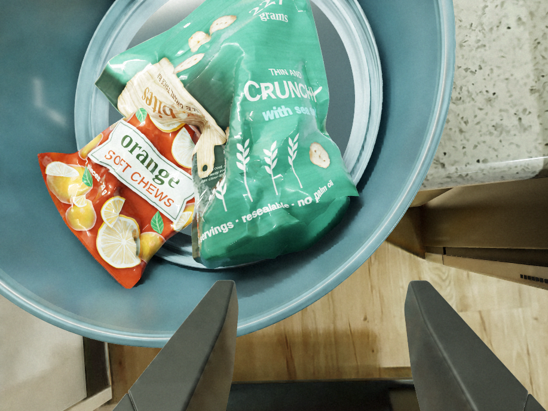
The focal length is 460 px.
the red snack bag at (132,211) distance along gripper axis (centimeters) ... 16.2
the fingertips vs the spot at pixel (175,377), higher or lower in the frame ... higher
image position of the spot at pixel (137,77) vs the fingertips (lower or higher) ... higher
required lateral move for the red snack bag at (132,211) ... left
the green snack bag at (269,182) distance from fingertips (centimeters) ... 14.4
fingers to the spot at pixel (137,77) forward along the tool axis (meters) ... 0.222
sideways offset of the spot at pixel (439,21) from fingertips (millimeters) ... 61 to the right
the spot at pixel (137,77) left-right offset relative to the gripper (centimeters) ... 11.4 to the left
